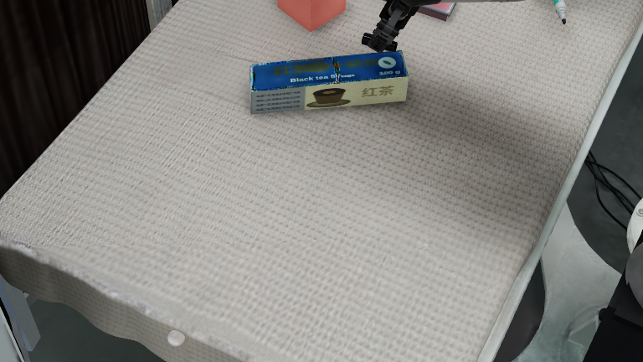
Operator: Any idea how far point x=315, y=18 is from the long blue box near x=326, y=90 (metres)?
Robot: 0.16
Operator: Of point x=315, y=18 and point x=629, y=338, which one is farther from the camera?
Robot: point x=315, y=18
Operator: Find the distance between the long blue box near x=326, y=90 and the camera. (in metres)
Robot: 1.31
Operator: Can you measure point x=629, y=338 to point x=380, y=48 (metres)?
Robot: 0.46
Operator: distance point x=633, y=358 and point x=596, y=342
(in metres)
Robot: 0.05
